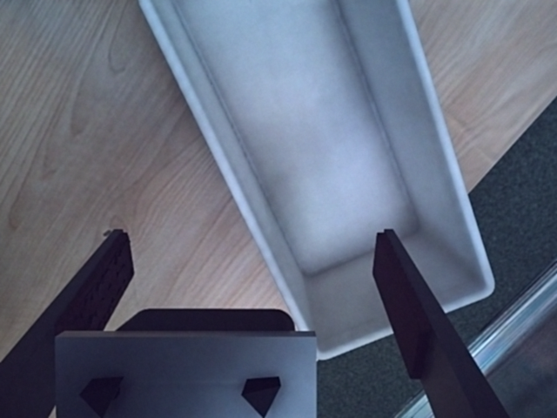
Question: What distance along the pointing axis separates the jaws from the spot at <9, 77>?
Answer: 0.139 m.

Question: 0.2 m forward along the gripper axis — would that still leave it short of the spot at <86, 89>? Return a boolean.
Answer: False

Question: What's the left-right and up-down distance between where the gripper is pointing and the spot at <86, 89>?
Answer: Left: 0.117 m, up: 0.040 m.

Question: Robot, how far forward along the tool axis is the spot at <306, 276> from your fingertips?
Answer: 0.115 m.

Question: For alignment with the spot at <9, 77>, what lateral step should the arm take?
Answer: Left: 0.165 m.

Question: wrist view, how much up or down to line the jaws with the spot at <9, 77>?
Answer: Up: 0.048 m.

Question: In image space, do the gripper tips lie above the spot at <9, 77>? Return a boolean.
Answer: False.

